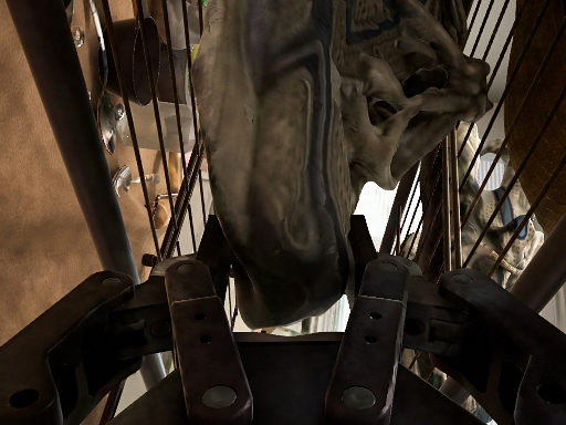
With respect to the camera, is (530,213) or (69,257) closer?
(530,213)

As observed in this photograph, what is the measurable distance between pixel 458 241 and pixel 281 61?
21.3 centimetres

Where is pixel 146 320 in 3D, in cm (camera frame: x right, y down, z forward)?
(-3.5, 2.8, 15.4)

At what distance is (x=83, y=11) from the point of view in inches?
20.43

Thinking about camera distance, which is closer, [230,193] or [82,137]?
[230,193]

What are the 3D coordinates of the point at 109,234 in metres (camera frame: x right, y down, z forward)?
(-0.067, 0.008, 0.232)

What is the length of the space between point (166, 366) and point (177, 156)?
1.341 m

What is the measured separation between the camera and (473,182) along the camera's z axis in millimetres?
481

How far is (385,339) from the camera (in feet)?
0.406

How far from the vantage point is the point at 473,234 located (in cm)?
44.9

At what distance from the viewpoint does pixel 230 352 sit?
0.119 meters

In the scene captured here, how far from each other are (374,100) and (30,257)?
35.2cm

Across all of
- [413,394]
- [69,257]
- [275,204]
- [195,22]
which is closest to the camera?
[413,394]

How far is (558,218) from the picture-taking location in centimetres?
23.2

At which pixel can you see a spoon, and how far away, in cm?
(103,121), 59.0 cm

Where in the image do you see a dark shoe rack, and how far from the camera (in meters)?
(61, 72), 0.169 meters

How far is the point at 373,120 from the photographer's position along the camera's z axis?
0.233 meters

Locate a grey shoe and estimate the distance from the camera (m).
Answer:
[370,103], 0.234 m

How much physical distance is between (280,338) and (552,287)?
13.0cm

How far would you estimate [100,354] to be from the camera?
16.2 cm
